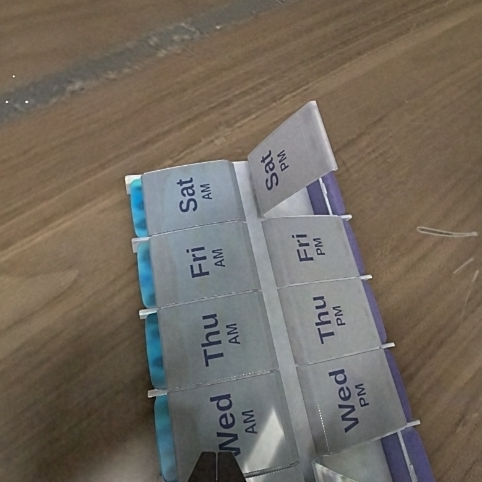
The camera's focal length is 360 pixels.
Input: The spot at (66, 114) - up or down from the tool axis in the wrist image?
a: down
b: up
Output: b: up
Input: Right or left: which way to slide the gripper toward the spot at (459, 114)?
a: right
b: left
Output: a: right
Input: In this picture, the spot at (66, 114) is left of the gripper or right?
a: right
b: left
Output: b: left
